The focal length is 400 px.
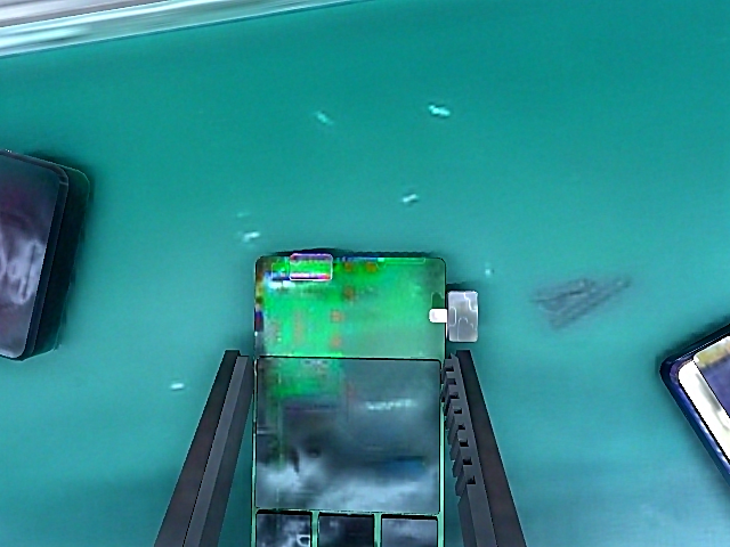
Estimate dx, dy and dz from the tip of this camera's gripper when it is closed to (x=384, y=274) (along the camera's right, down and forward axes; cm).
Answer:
(1.0, -2.6, 0.1)

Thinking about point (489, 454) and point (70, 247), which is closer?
point (489, 454)

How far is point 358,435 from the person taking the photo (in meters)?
0.11

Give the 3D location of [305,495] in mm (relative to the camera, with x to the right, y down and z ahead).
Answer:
(-17, 62, 112)

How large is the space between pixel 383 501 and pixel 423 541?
0.60 inches

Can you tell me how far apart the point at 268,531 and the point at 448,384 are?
0.07 m

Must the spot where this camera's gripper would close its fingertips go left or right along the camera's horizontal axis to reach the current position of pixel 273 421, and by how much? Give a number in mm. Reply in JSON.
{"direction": "left", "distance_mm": 21}

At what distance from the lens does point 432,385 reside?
11.2cm

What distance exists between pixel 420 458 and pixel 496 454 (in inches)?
1.11

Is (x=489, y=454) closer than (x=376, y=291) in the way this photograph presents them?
Yes

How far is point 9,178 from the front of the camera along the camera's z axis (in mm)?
113

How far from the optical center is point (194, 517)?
0.264 ft

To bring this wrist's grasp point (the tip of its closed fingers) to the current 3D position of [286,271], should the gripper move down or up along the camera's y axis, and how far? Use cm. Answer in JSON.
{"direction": "up", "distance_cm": 2.7}

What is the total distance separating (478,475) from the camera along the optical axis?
0.283 feet

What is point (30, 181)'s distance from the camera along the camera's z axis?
113 millimetres

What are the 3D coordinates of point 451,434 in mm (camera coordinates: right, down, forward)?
(21, 40, 100)

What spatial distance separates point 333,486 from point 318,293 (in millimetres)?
54

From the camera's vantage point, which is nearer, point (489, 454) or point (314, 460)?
point (489, 454)

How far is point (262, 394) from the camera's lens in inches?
4.47

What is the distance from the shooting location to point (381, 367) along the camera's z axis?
0.11 metres

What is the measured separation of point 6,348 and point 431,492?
0.421 feet

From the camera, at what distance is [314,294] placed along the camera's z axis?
4.54 inches

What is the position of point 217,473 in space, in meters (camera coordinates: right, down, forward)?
(-0.032, 0.043, 0.087)

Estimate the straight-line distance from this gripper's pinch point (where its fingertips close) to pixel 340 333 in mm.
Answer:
9
